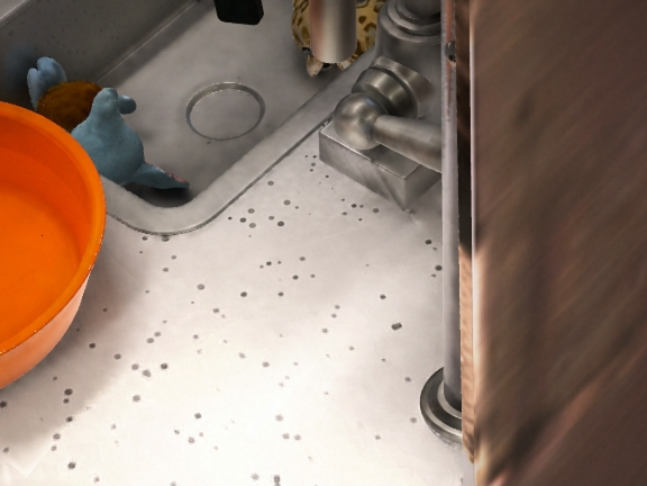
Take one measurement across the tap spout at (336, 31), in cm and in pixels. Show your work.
True span ~ 1.8 cm
Opposite edges: (310, 31), (357, 31)
Span in pixels = 357 - 310 = 47 px
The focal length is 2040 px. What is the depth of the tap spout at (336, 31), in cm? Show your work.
Distance from the camera = focal length * true span / span in pixels = 2040 * 1.8 / 47 = 78.1 cm
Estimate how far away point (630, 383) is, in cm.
87.2
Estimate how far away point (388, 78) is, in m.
0.88
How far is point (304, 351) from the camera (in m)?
0.85
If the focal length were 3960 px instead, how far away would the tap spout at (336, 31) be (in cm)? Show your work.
Distance from the camera = focal length * true span / span in pixels = 3960 * 1.8 / 47 = 151.7 cm
